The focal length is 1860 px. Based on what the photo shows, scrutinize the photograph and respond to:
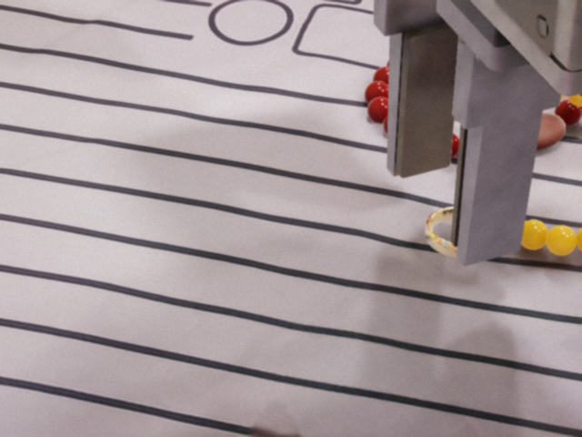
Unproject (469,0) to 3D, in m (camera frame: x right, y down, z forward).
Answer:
(0.037, -0.045, 0.384)

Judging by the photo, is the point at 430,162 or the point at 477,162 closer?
the point at 477,162

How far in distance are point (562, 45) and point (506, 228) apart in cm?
10.5

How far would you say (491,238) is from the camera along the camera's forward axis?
44.5 centimetres

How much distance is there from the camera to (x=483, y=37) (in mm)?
382

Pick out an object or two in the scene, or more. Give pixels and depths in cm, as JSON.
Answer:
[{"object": "gold hoop earring", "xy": [441, 248], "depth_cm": 46.5}, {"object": "yellow bead bracelet", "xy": [564, 237], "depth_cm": 46.3}]

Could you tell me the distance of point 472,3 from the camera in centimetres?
38.3

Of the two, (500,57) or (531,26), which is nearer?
(531,26)

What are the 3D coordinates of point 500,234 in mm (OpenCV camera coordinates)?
(50, 4, 445)

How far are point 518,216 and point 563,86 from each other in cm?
9.7

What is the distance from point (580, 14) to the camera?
1.113ft

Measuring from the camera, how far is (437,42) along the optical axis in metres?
0.45

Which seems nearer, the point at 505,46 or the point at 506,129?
the point at 505,46

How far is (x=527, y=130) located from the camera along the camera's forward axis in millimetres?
426

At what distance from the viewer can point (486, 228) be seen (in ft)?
1.45

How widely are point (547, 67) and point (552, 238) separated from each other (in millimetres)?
117

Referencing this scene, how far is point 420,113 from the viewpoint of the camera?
462 mm

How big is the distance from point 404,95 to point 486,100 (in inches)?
1.83
